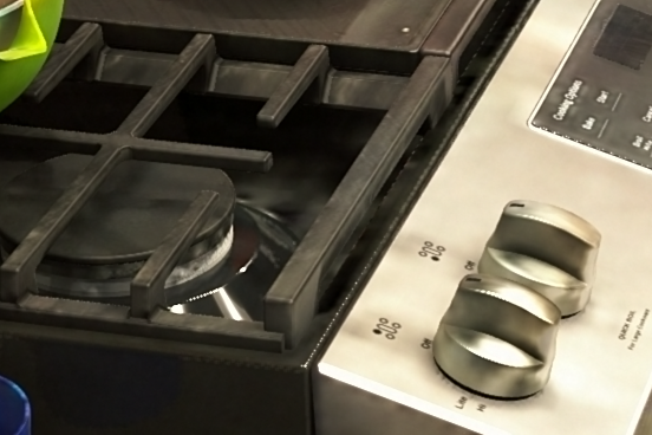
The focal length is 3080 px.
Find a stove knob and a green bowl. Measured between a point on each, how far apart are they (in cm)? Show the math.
Stove knob: at (502, 331), depth ≈ 127.6 cm
Green bowl: at (1, 76), depth ≈ 135.7 cm
Offset across the image ≈ 24.5 cm
Depth offset = 135.7 - 127.6 = 8.1 cm
Straight-line distance = √(offset across the image² + depth offset²) = √(24.5² + 8.1²) = 25.8 cm
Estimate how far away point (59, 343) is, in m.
1.284
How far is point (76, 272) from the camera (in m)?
1.369
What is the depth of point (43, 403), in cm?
129.8
